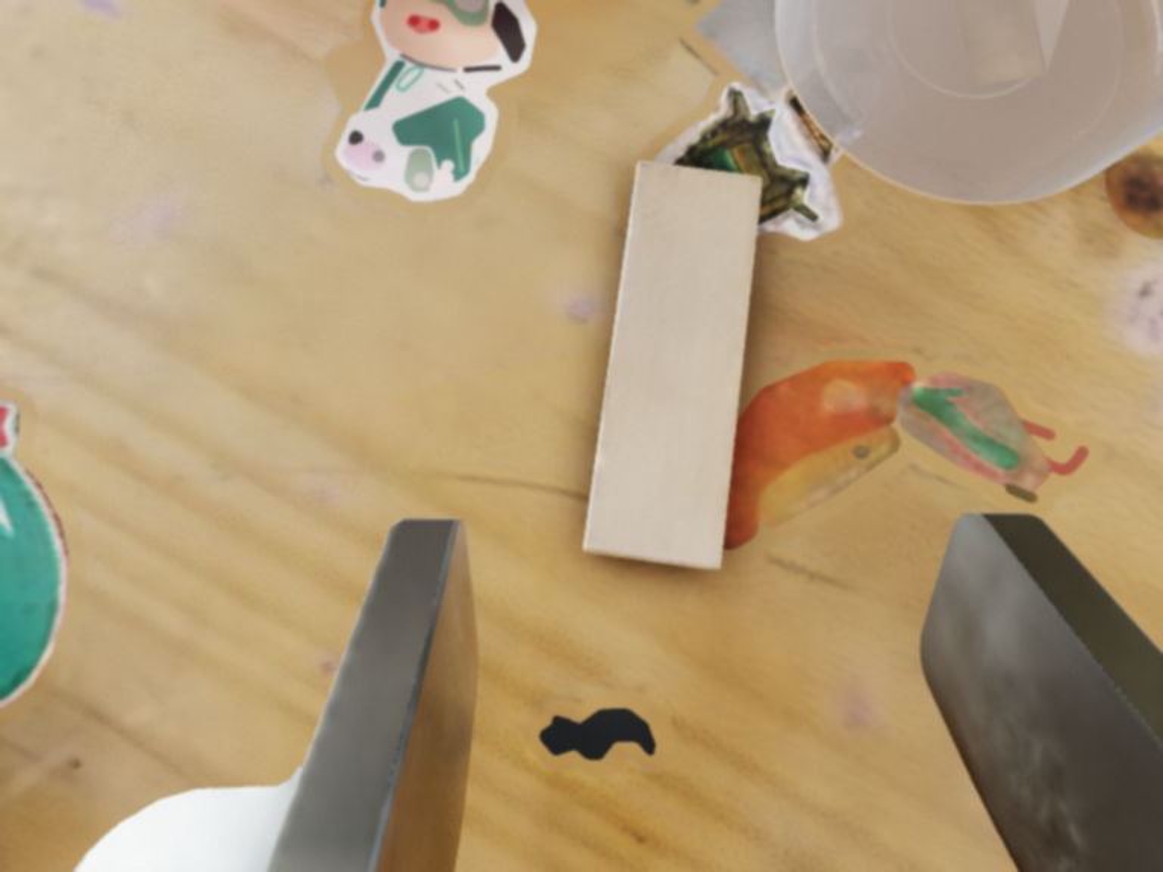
true width of the long wooden block seen at 694,279 (centimeters): 2.4
real length of the long wooden block seen at 694,279 (centimeters): 7.5
distance from camera to the long wooden block seen at 694,279 (centimeters): 13.9
